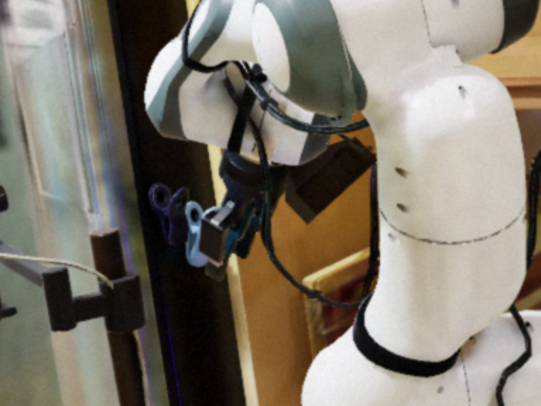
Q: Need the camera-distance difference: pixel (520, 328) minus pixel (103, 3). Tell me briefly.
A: I'd say -0.49 meters.
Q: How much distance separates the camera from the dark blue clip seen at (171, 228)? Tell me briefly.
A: The depth is 2.01 meters.
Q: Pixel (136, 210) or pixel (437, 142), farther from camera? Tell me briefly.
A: I think pixel (136, 210).
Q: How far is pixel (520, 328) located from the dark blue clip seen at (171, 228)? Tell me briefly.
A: That's roughly 0.63 meters.
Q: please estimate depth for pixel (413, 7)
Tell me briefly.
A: 1.32 meters.
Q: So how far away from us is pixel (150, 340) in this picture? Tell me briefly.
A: Somewhere near 2.02 meters.
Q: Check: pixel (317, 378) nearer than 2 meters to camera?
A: yes
